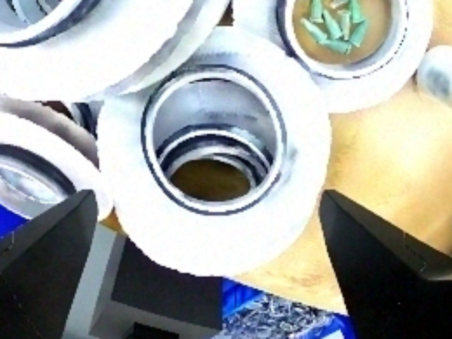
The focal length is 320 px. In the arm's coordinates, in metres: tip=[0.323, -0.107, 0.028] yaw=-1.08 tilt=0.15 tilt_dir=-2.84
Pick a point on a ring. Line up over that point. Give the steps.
Ring: pixel (117, 160)
Where the gripper would land: (211, 125)
Error right in the image ~ -0.045 m
Error up in the image ~ -0.011 m
Image right, in the arm's axes = (cos(yaw), sin(yaw)) = (cos(-1.08), sin(-1.08)) = (0.471, -0.882)
Image up, in the arm's axes = (-sin(yaw), cos(yaw)) = (0.882, 0.471)
Move = error right * image right + error up * image up = -0.045 * (0.471, -0.882) + (-0.011) * (0.882, 0.471) = (-0.031, 0.035) m
Goal = tip + move = (0.323, -0.107) + (-0.031, 0.035) = (0.292, -0.072) m
Length of the move = sqrt((-0.031)**2 + 0.035**2) = 0.047 m
Lined up already (within 0.02 m)? 0.047 >= 0.02, so no
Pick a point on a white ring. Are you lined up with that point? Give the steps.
White ring: pixel (14, 145)
Where the gripper would land: (211, 125)
Error right in the image ~ -0.106 m
Error up in the image ~ -0.007 m
Image right, in the arm's axes = (cos(yaw), sin(yaw)) = (cos(-1.08), sin(-1.08)) = (0.471, -0.882)
Image up, in the arm's axes = (-sin(yaw), cos(yaw)) = (0.882, 0.471)
Move = error right * image right + error up * image up = -0.106 * (0.471, -0.882) + (-0.007) * (0.882, 0.471) = (-0.056, 0.090) m
Goal = tip + move = (0.323, -0.107) + (-0.056, 0.090) = (0.267, -0.017) m
Length of the move = sqrt((-0.056)**2 + 0.090**2) = 0.106 m
Lined up (within 0.02 m)? 0.106 >= 0.02, so no
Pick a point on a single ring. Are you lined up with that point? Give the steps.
Single ring: pixel (256, 9)
Where the gripper would land: (211, 125)
Error right in the image ~ 0.021 m
Error up in the image ~ 0.051 m
Image right, in the arm's axes = (cos(yaw), sin(yaw)) = (cos(-1.08), sin(-1.08)) = (0.471, -0.882)
Image up, in the arm's axes = (-sin(yaw), cos(yaw)) = (0.882, 0.471)
Move = error right * image right + error up * image up = 0.021 * (0.471, -0.882) + 0.051 * (0.882, 0.471) = (0.055, 0.005) m
Goal = tip + move = (0.323, -0.107) + (0.055, 0.005) = (0.378, -0.102) m
Length of the move = sqrt(0.055**2 + 0.005**2) = 0.055 m
Lined up (within 0.02 m)? 0.055 >= 0.02, so no
